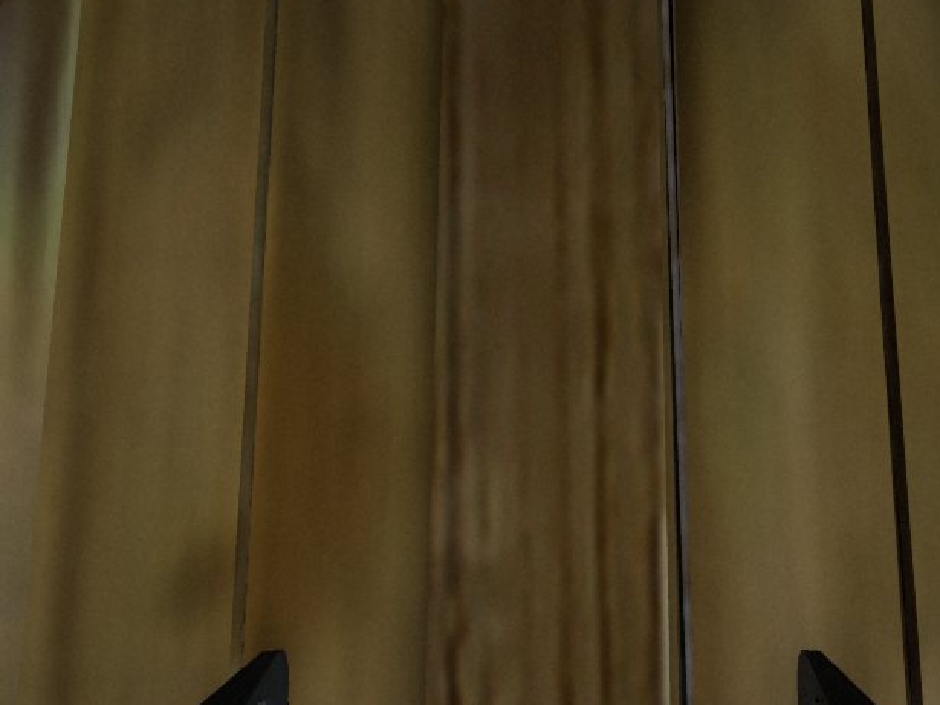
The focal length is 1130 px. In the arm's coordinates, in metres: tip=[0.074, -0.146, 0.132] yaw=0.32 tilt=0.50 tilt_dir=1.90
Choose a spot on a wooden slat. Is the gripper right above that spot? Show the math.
Wooden slat: at (141, 175)
Going straight down, the gripper lands at: (559, 639)
Offset right in the picture ~ -0.067 m
Offset up in the picture ~ 0.070 m
Picture right, in the arm's axes = (cos(yaw), sin(yaw)) = (cos(0.32), sin(0.32)) = (0.949, 0.315)
Picture up, in the arm's axes = (-sin(yaw), cos(yaw)) = (-0.315, 0.949)
Move = offset right * picture right + offset up * picture up = -0.067 * (0.949, 0.315) + 0.070 * (-0.315, 0.949) = (-0.086, 0.045) m
New position = tip + move = (0.074, -0.146) + (-0.086, 0.045) = (-0.012, -0.101) m
Length of the move = sqrt((-0.086)**2 + 0.045**2) = 0.097 m
Lined up (within 0.02 m)? 0.097 >= 0.02, so no
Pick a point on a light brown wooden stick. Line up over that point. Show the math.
Light brown wooden stick: at (546, 6)
Going straight down, the gripper lands at: (559, 639)
Offset right in the picture ~ -0.003 m
Offset up in the picture ~ 0.089 m
Picture right, in the arm's axes = (cos(yaw), sin(yaw)) = (cos(0.32), sin(0.32)) = (0.949, 0.315)
Picture up, in the arm's axes = (-sin(yaw), cos(yaw)) = (-0.315, 0.949)
Move = offset right * picture right + offset up * picture up = -0.003 * (0.949, 0.315) + 0.089 * (-0.315, 0.949) = (-0.031, 0.084) m
New position = tip + move = (0.074, -0.146) + (-0.031, 0.084) = (0.043, -0.062) m
Length of the move = sqrt((-0.031)**2 + 0.084**2) = 0.090 m
Already lined up (within 0.02 m)? 0.090 >= 0.02, so no
